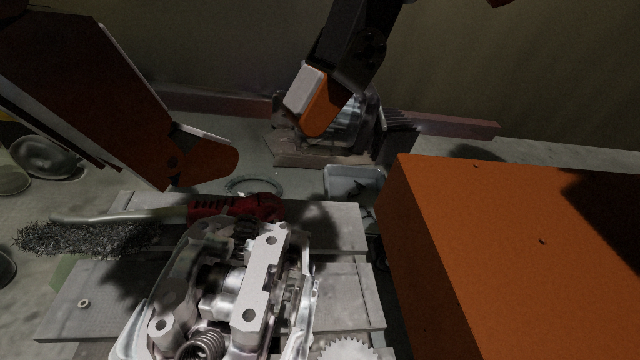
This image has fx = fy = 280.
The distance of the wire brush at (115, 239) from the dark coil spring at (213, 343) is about 176 mm.
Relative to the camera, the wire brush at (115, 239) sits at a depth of 286 mm.
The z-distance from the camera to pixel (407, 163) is 526 mm.
